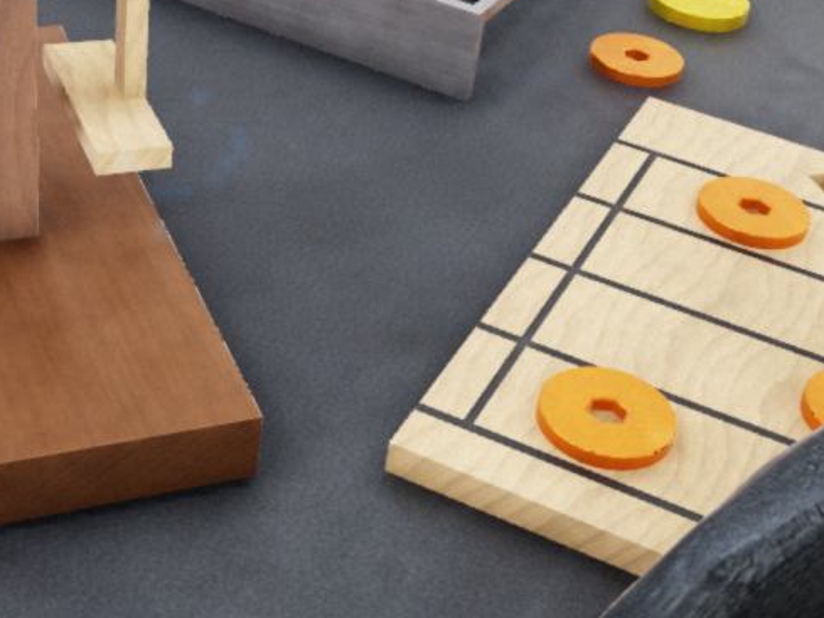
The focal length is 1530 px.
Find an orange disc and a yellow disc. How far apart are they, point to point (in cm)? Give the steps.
Orange disc: at (713, 196), depth ≈ 35.2 cm
Yellow disc: at (716, 7), depth ≈ 45.4 cm
Difference in the image plane ≈ 6.5 cm
Depth difference = 45.4 − 35.2 = 10.2 cm
Distance = √(difference in the image plane² + depth difference²) = √(6.5² + 10.2²) = 12.1 cm
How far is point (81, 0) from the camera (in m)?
0.419
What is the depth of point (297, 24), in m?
0.410
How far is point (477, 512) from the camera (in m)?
0.273
